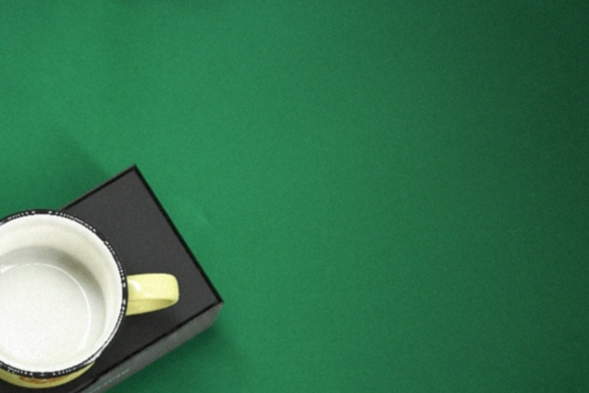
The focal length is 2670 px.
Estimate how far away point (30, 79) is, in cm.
167.5
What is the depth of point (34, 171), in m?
1.663
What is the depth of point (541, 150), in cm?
168.6
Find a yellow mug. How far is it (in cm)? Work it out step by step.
Position in the image: (40, 274)
Edge pixels: (1, 218), (103, 353)
Span in pixels = sqrt((103 - 1)**2 + (353 - 218)**2) = 169 px
Real span ~ 9.4 cm
Distance from the camera = focal length * real span / span in pixels = 2670 * 9.4 / 169 = 148.5 cm
